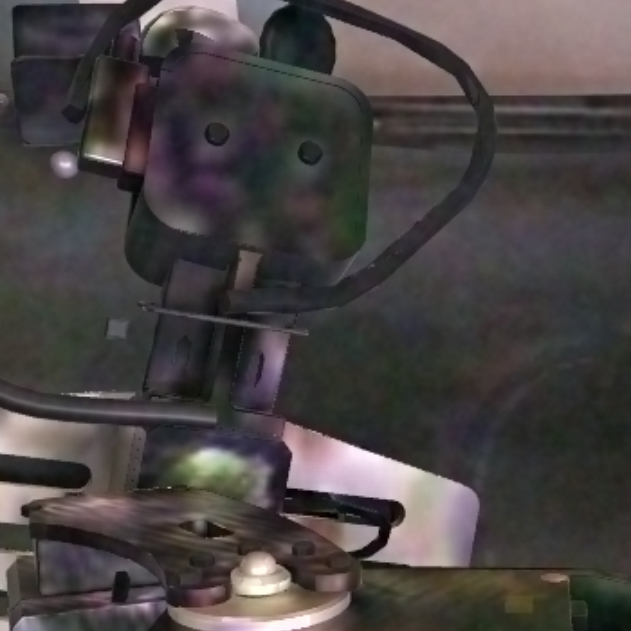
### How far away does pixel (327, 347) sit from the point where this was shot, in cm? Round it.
about 51 centimetres

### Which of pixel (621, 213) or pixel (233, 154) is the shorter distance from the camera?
pixel (233, 154)

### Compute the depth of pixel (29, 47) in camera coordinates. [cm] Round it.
about 47 centimetres

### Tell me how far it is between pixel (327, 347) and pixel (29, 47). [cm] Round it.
about 15 centimetres

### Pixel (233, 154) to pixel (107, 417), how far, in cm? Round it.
about 6 centimetres

